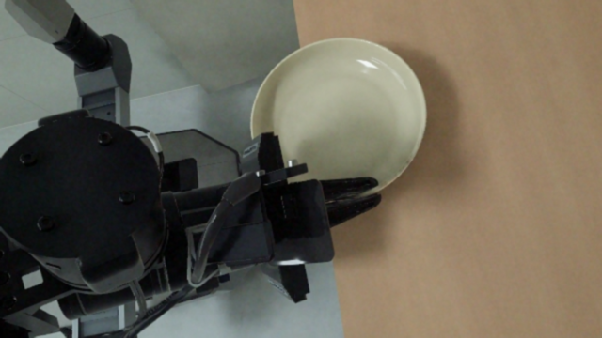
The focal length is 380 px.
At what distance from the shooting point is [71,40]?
775 millimetres

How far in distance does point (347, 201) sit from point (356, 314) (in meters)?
0.10

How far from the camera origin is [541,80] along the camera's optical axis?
33.9cm

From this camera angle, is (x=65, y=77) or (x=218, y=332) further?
(x=65, y=77)

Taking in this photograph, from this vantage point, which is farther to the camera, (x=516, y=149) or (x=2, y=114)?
(x=2, y=114)

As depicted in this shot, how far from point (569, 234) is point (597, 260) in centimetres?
2.6

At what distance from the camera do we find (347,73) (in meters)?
0.34

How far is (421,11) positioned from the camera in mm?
380

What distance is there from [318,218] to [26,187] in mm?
115

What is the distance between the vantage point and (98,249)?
0.13m

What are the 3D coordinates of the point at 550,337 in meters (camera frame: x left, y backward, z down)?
(-0.184, -0.282, 0.124)

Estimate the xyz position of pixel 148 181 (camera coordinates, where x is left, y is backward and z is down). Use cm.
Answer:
(6.0, -15.0, 0.5)

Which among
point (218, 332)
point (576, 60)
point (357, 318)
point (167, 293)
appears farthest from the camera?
point (218, 332)

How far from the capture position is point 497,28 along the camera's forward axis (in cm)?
36.1

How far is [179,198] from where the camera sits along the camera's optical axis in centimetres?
22.4

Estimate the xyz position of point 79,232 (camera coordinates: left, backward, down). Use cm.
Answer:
(7.8, -13.4, 2.2)

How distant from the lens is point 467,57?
357 mm

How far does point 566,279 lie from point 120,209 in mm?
315

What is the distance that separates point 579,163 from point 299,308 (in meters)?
0.88

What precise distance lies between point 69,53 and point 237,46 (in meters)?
0.40

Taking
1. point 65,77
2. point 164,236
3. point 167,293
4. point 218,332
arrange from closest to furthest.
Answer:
point 164,236
point 167,293
point 218,332
point 65,77

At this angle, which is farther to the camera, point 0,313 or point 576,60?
point 576,60

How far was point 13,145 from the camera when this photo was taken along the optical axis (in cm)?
14.3
